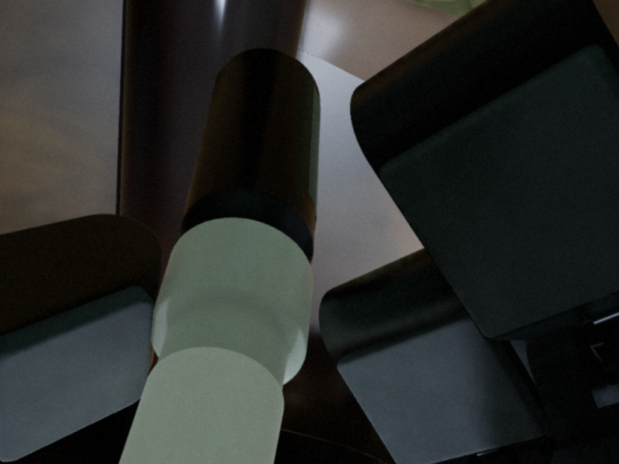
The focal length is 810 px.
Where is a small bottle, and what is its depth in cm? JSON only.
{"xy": [237, 296], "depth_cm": 11.3}
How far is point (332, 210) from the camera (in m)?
0.352
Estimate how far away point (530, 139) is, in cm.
7.8
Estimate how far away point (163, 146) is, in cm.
25.8
